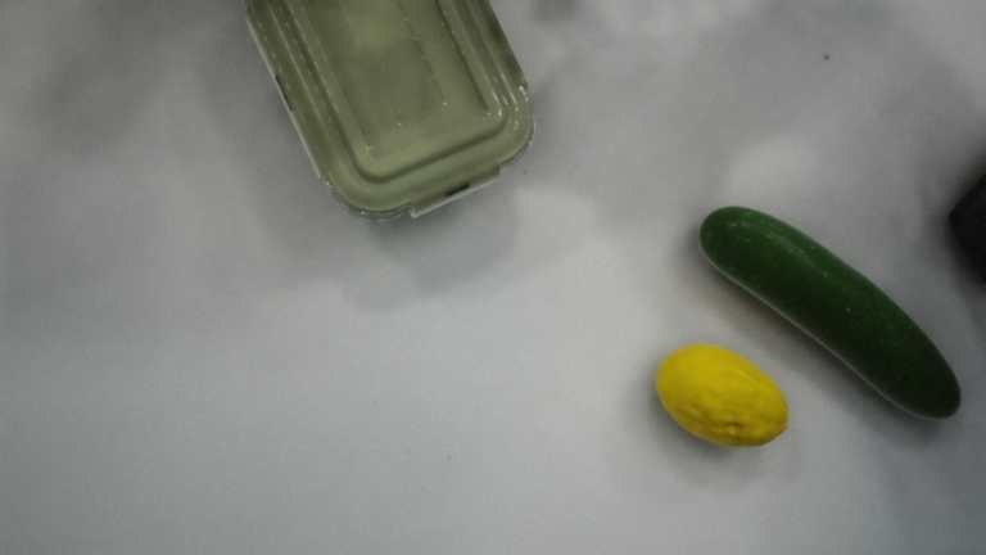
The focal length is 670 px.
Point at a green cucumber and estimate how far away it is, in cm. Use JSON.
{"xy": [776, 264], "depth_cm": 33.8}
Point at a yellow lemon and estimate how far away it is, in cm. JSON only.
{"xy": [692, 397], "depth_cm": 32.8}
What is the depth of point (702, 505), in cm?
36.5
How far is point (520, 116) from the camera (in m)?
0.314
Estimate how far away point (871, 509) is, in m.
0.375
